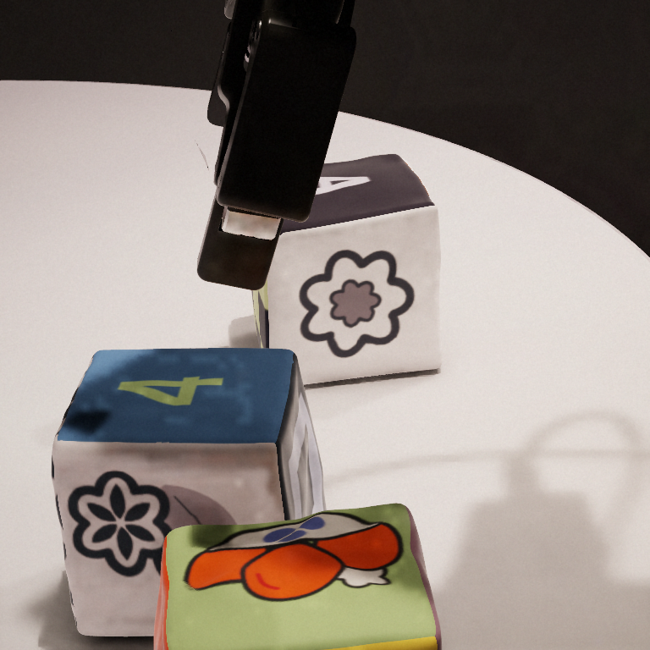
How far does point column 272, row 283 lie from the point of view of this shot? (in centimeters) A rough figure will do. approx. 84 centimeters
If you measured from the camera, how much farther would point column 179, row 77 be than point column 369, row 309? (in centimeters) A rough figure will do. approx. 110 centimeters
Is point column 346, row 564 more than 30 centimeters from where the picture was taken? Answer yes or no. yes
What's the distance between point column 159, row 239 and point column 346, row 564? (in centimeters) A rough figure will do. approx. 48 centimeters
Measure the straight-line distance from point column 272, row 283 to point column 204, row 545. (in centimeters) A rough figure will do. approx. 25 centimeters
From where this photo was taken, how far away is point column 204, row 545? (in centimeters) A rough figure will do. approx. 60 centimeters
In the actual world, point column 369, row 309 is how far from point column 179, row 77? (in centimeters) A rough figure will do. approx. 113 centimeters
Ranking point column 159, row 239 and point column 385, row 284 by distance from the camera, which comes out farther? point column 159, row 239
